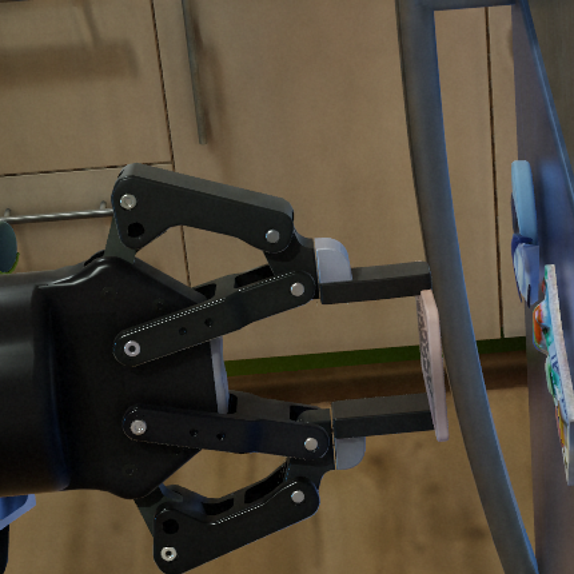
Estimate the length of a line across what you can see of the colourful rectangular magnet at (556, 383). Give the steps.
True size ≈ 8.1 cm
Endpoints: (543, 300), (572, 485)
Size in pixels = √((572 − 543)² + (485 − 300)²) = 187 px
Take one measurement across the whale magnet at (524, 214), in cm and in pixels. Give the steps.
True size ≈ 7.0 cm
Endpoints: (523, 160), (526, 301)
Size in pixels = √((526 − 523)² + (301 − 160)²) = 141 px
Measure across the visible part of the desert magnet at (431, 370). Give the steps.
True size ≈ 5.1 cm
Endpoints: (425, 289), (438, 441)
Size in pixels = √((438 − 425)² + (441 − 289)²) = 153 px
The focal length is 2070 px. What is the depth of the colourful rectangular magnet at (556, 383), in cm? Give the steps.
Distance = focal length × true size ÷ size in pixels = 2070 × 8.1 ÷ 187 = 89.7 cm
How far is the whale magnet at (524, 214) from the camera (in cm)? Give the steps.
Distance = focal length × true size ÷ size in pixels = 2070 × 7.0 ÷ 141 = 102.8 cm
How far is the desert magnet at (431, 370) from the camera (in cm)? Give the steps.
Distance = focal length × true size ÷ size in pixels = 2070 × 5.1 ÷ 153 = 69.0 cm
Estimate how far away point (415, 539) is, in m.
2.632
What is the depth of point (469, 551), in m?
2.603
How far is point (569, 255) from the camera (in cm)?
86.0
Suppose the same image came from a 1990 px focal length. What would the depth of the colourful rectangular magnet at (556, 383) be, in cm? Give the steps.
Distance = focal length × true size ÷ size in pixels = 1990 × 8.1 ÷ 187 = 86.2 cm
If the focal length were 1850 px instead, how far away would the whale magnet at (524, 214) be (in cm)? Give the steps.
Distance = focal length × true size ÷ size in pixels = 1850 × 7.0 ÷ 141 = 91.8 cm
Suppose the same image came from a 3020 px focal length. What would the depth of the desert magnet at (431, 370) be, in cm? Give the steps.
Distance = focal length × true size ÷ size in pixels = 3020 × 5.1 ÷ 153 = 100.7 cm
